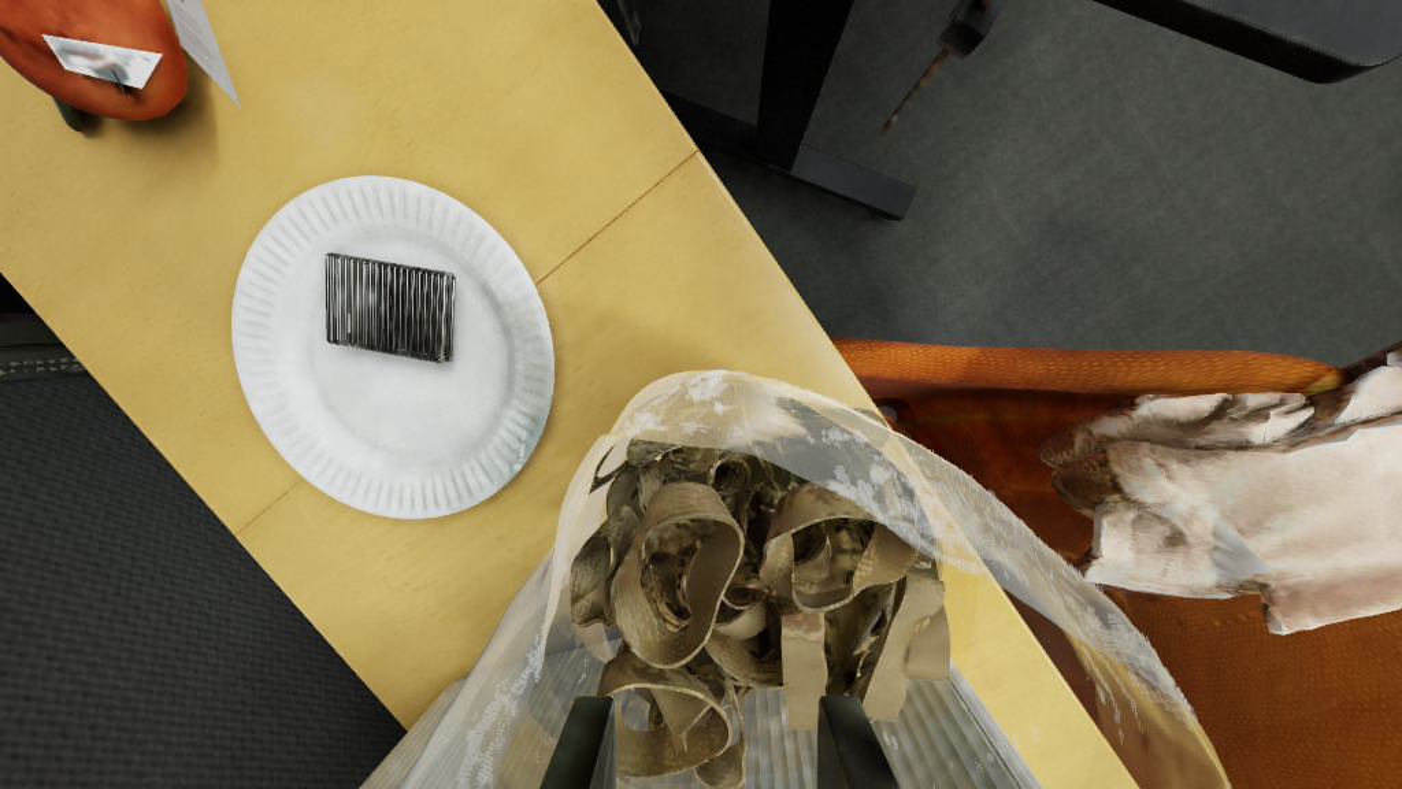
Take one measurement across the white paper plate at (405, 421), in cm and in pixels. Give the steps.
Actual span ~ 22.7 cm
Edges: (267, 222), (517, 472)
Span in pixels = sqrt((517 - 267)**2 + (472 - 222)**2) = 354 px
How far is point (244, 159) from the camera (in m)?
0.287
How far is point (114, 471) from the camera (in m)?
0.342
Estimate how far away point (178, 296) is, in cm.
30.9
